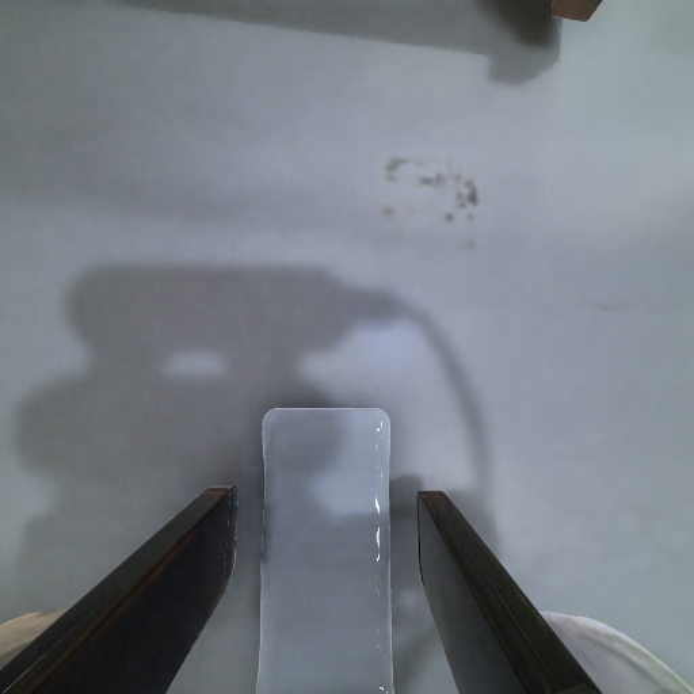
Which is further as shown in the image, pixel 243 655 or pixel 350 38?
pixel 350 38

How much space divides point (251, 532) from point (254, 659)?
0.034 m

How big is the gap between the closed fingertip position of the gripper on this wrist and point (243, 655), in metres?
0.048

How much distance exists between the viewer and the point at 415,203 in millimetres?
75

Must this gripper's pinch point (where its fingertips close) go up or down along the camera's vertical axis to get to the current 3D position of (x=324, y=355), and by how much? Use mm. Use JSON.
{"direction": "up", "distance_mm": 45}

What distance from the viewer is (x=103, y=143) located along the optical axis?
7.8 centimetres

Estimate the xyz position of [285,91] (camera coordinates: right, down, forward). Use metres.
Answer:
(-0.023, -0.097, 0.080)

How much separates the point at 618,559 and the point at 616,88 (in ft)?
0.536

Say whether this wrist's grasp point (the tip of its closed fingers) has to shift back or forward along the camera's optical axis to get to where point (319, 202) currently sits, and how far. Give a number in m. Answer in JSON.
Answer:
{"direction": "forward", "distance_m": 0.018}

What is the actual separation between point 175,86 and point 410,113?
90 millimetres

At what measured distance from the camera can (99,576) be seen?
0.063 m

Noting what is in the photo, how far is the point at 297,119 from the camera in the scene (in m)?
0.079

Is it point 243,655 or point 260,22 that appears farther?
point 260,22

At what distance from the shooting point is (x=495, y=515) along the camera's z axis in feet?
0.211

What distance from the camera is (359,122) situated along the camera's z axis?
79 mm

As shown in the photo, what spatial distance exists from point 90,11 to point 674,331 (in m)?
0.248

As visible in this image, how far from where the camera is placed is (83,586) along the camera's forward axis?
6.3cm

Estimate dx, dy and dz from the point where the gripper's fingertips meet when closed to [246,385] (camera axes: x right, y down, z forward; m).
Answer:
(-0.028, -0.035, 0.012)

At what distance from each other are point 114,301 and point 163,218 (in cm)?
3.3

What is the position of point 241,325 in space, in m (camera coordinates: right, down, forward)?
(-0.035, -0.007, 0.071)

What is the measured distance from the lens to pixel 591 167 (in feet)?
0.251

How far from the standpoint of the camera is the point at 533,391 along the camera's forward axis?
6.8cm

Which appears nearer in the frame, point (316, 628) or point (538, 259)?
point (316, 628)

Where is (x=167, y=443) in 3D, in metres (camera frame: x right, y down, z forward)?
(-0.057, 0.031, 0.067)

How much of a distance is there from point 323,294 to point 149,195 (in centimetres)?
7.3
